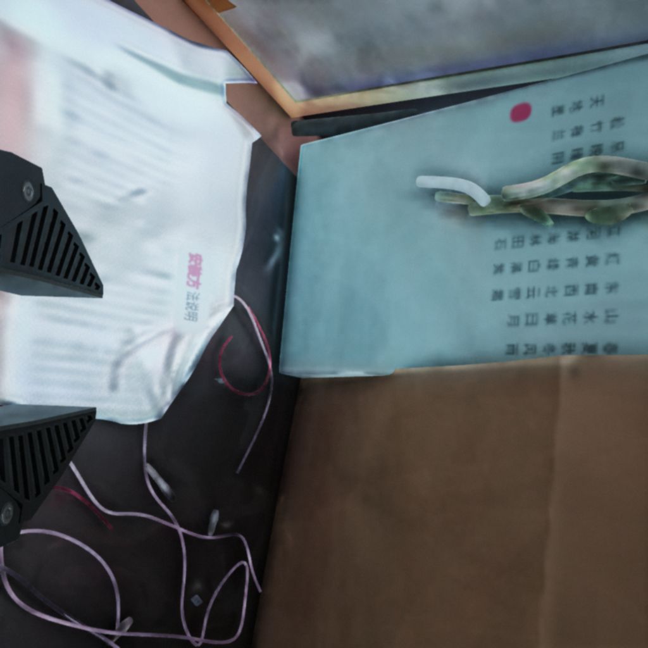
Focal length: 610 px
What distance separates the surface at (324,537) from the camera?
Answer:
Approx. 12.5 inches.
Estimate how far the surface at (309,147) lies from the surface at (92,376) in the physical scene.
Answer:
Approx. 7.9 inches.
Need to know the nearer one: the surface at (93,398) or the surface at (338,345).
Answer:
The surface at (93,398).
